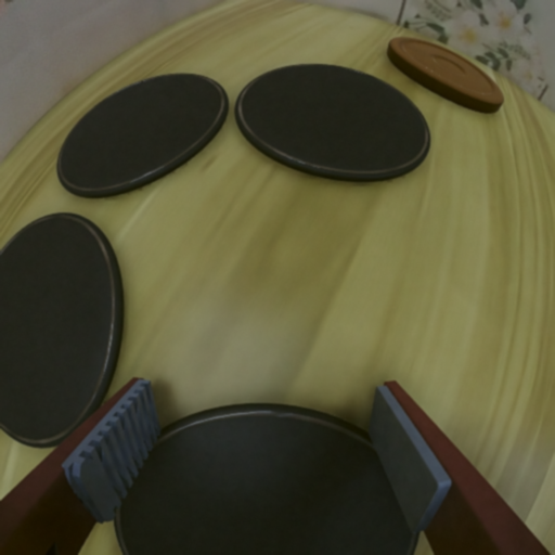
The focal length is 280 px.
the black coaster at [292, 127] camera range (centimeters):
12.1
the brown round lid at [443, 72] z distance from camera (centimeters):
14.8
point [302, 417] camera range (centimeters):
7.7
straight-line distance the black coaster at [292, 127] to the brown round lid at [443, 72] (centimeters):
15.4
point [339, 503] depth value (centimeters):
6.6
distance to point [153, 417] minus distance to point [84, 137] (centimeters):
-5.3
